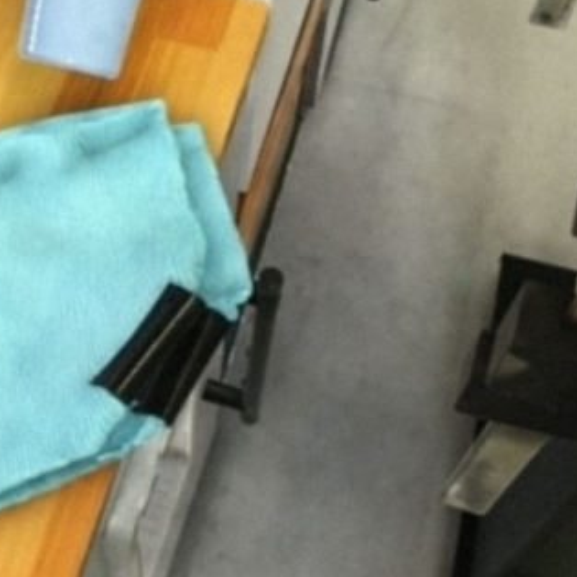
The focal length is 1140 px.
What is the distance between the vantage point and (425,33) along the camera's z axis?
4.128 ft

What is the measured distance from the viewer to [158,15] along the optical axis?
1.682ft

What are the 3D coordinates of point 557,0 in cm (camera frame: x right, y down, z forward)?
(13.3, -14.3, 56.7)

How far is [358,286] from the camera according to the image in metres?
1.107

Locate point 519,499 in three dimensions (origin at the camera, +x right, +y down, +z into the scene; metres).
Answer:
(0.160, 0.146, 0.829)

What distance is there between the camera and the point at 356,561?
0.988 metres

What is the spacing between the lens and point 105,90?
1.610ft

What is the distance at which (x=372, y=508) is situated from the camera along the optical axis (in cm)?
101.0

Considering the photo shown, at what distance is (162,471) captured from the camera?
0.680 m

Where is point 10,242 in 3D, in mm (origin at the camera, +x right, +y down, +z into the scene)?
(-109, -18, 439)

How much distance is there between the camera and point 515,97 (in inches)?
48.32

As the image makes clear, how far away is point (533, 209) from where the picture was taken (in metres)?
1.164

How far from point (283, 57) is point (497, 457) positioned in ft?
1.054
